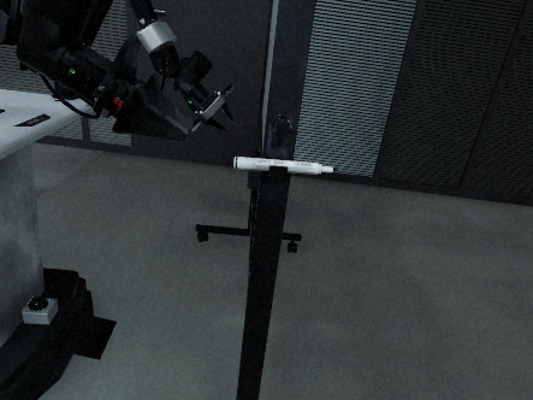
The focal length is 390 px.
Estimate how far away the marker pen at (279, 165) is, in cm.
50.1
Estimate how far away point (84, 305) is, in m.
1.377
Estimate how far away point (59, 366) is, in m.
1.134
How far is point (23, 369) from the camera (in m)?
1.037
